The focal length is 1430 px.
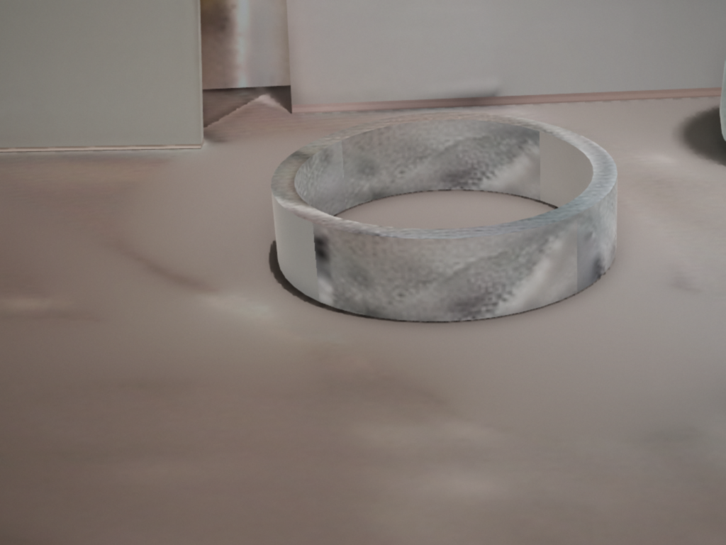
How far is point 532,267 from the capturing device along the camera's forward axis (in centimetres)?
33.8

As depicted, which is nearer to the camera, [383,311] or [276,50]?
[383,311]

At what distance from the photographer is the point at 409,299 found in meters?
0.339

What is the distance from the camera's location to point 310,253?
1.143 feet

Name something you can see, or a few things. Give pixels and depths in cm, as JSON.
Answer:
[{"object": "tape roll", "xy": [306, 179], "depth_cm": 38.4}]

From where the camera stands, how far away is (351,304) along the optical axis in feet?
1.134

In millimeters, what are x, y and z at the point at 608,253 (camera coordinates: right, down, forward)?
(62, -5, 360)

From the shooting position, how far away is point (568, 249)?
1.124 ft

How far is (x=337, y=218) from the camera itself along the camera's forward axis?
34.5 centimetres

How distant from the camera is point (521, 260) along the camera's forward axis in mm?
336

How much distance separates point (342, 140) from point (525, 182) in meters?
0.053

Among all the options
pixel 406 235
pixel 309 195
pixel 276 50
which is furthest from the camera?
pixel 276 50

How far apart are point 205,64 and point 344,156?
0.127 meters

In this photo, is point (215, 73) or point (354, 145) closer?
point (354, 145)

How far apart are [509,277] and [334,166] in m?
0.079

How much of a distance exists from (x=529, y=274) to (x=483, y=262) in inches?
0.49

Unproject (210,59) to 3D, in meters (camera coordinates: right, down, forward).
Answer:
(-0.054, -0.075, 0.506)

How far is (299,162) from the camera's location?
382 mm
